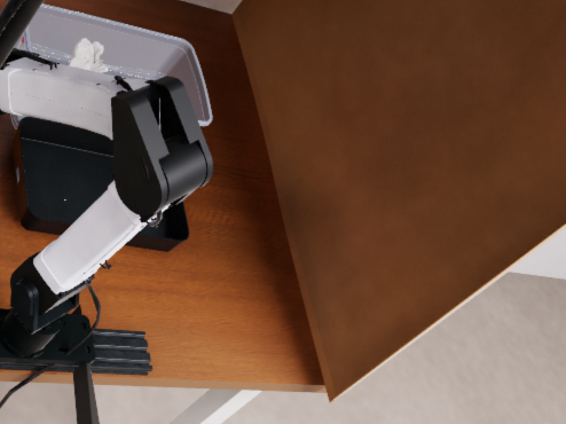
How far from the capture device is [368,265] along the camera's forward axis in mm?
1619

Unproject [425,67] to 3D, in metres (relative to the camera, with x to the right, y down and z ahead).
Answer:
(0.211, -0.216, 1.579)

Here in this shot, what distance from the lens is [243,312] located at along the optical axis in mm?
1648

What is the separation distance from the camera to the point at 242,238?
1740mm

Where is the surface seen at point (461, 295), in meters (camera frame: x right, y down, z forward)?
(0.240, 0.112, 1.453)

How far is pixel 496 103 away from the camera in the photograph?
4.756 feet

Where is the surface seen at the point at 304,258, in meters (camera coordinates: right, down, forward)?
(0.034, 0.077, 1.757)

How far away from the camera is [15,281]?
125.6cm

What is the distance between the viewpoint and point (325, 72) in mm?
1792

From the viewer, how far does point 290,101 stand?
6.137ft

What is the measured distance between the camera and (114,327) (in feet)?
4.87

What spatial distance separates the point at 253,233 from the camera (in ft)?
5.79
